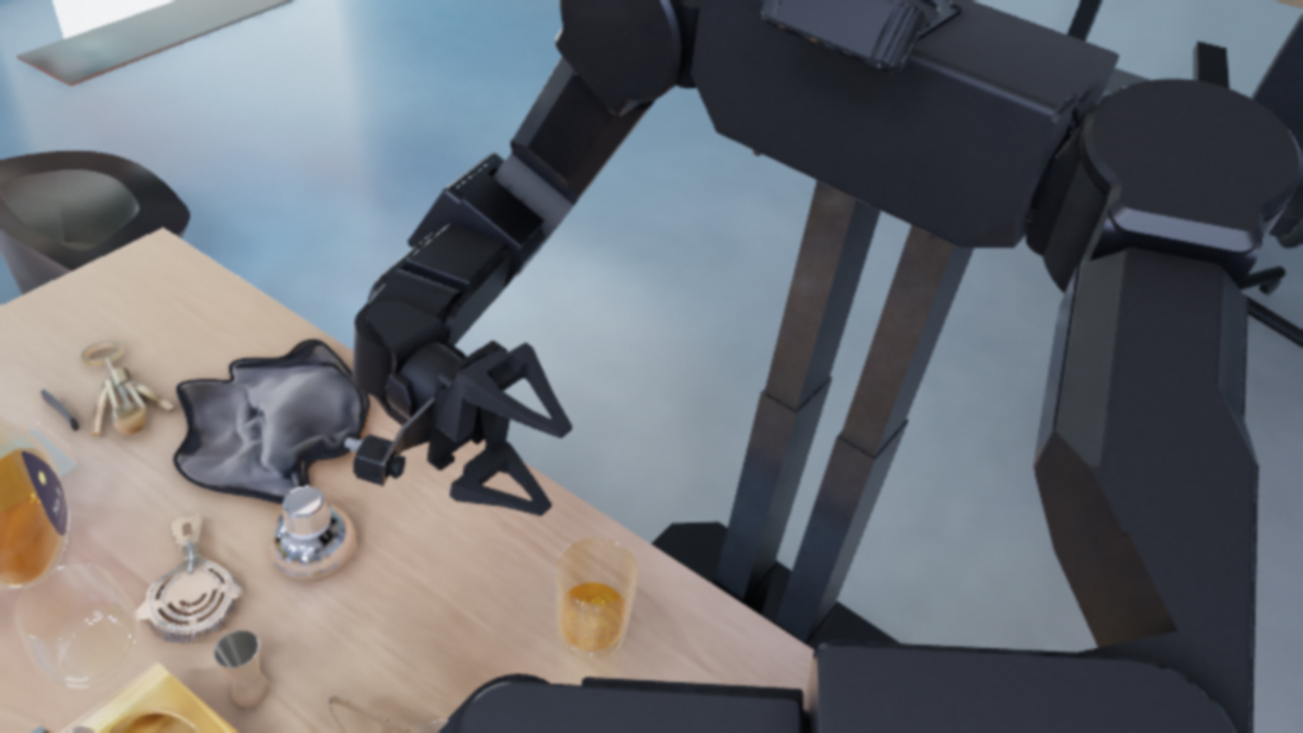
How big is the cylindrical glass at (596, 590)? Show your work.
Real size: about 12.2 cm
Endpoints: (596, 538), (596, 660)
Size in pixels = 660 - 538 = 122 px
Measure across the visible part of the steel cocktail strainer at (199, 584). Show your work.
Real size: about 7.1 cm
Endpoints: (168, 572), (237, 600)
Size in pixels = sqrt((237 - 168)^2 + (600 - 572)^2) = 74 px
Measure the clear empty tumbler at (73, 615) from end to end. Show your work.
Real size: about 11.2 cm
Endpoints: (51, 571), (106, 682)
Size in pixels = sqrt((106 - 51)^2 + (682 - 571)^2) = 124 px
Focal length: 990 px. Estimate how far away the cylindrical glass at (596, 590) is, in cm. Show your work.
Depth = focal length * real size / size in pixels = 990 * 12.2 / 122 = 99.0 cm
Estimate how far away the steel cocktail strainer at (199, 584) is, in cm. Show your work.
Depth = focal length * real size / size in pixels = 990 * 7.1 / 74 = 95.0 cm
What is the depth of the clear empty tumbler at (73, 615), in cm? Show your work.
Depth = focal length * real size / size in pixels = 990 * 11.2 / 124 = 89.4 cm
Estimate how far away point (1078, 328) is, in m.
0.547
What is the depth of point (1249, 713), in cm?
41.1
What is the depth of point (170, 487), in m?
1.082
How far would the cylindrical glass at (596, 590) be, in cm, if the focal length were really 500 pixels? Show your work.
Depth = focal length * real size / size in pixels = 500 * 12.2 / 122 = 50.0 cm
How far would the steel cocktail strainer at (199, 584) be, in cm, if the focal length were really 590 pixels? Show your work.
Depth = focal length * real size / size in pixels = 590 * 7.1 / 74 = 56.6 cm
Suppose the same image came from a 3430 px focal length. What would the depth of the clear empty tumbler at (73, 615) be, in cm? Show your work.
Depth = focal length * real size / size in pixels = 3430 * 11.2 / 124 = 309.8 cm
